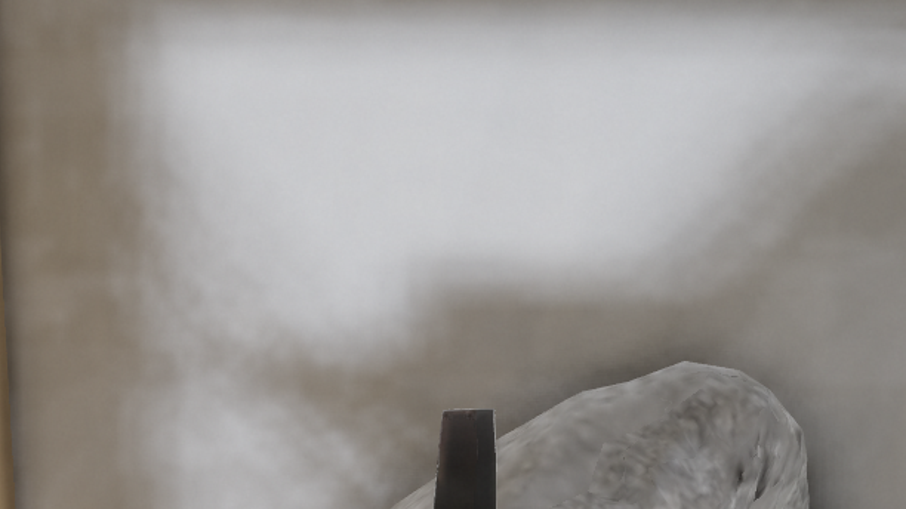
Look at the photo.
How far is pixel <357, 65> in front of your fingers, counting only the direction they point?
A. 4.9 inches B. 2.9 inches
B.
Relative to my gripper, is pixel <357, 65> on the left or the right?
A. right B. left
B.
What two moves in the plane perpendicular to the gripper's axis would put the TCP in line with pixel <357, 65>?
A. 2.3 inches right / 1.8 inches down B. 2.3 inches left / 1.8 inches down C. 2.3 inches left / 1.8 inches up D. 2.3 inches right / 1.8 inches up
C.
